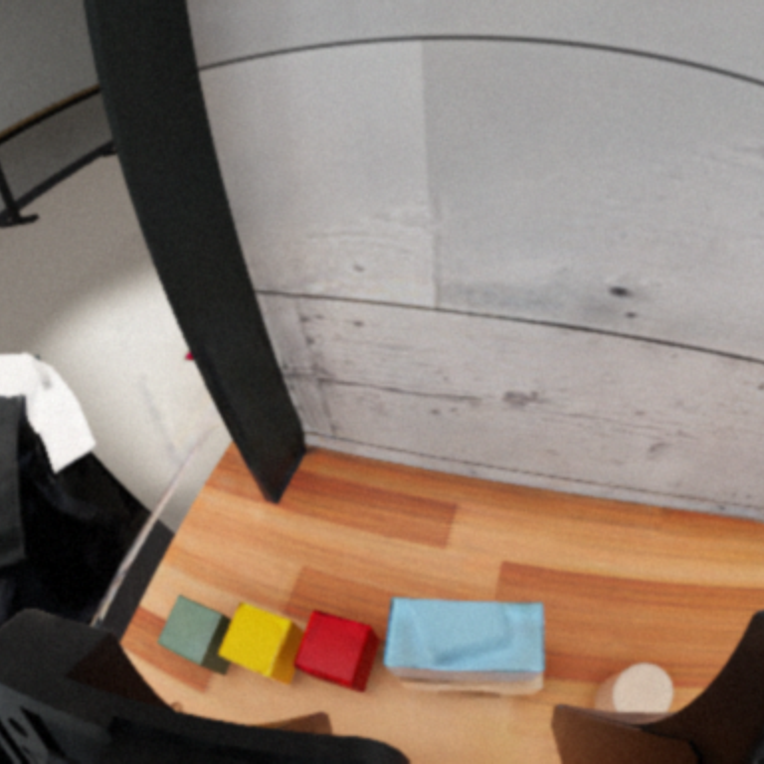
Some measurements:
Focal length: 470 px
Query: Relative to my gripper, is the yellow block at x=267, y=645 on the left or the right?
Result: Left, no doubt.
Query: How far left or right, up or down, and forward or back must the fingertips move to reach the blue block at x=514, y=651?
Result: I'd say 28 mm right, 10 mm up and 27 mm forward.
Query: After going 40 mm forward, am I still short of the yellow block at x=267, y=645?
Result: Yes.
Query: Sighting down the gripper, is the green block at x=203, y=631 within 50 mm of that line?
Result: No.
Query: Looking down the gripper's axis, how far ahead of the tips is the wooden arch block at x=530, y=685?
Result: It's 36 mm.
